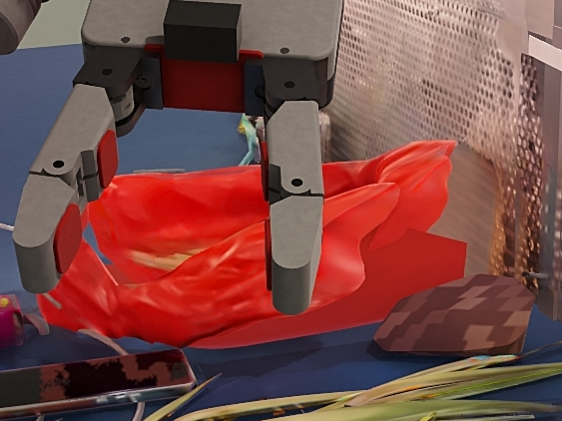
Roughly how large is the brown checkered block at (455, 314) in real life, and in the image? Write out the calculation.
Real size ≈ 12.2 cm
Edge pixels: (389, 312), (530, 317)
Size in pixels = √((530 - 389)² + (317 - 312)²) = 141 px
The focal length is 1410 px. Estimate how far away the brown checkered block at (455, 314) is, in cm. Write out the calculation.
Distance = focal length × real size / size in pixels = 1410 × 12.2 / 141 = 122.0 cm
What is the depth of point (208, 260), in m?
1.148
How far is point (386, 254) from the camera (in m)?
1.206
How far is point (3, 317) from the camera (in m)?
1.252
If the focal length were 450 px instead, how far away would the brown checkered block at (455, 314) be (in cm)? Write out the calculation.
Distance = focal length × real size / size in pixels = 450 × 12.2 / 141 = 38.9 cm
